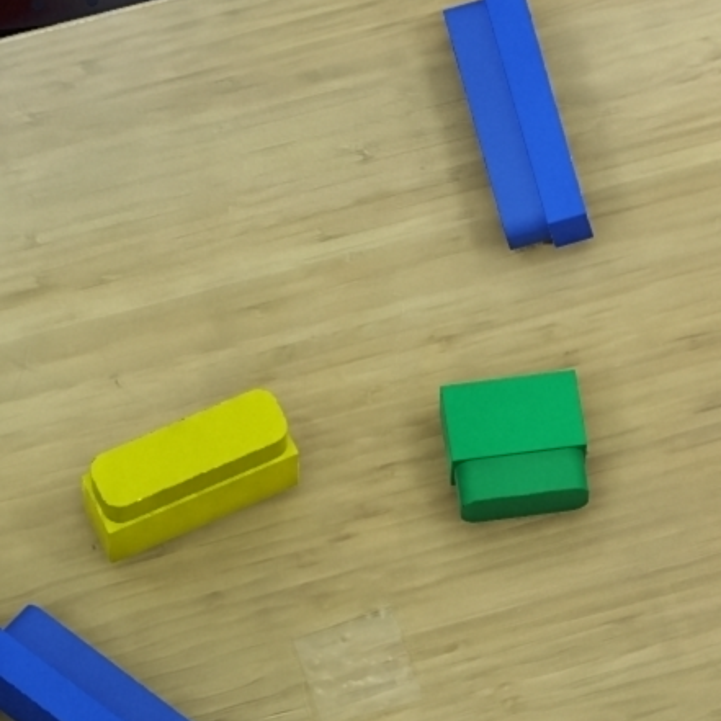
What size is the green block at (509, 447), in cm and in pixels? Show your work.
Real size ~ 6.5 cm
Endpoints: (446, 455), (586, 438)
Size in the image = sqrt((586 - 446)**2 + (455 - 438)**2) = 141 px
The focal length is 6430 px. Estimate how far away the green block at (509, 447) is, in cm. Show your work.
Depth = focal length * real size / size in the image = 6430 * 6.5 / 141 = 296.4 cm
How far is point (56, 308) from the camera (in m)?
3.012
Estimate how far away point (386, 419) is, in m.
3.003
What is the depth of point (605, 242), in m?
3.045
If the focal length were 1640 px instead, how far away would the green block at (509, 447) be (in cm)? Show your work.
Depth = focal length * real size / size in the image = 1640 * 6.5 / 141 = 75.6 cm
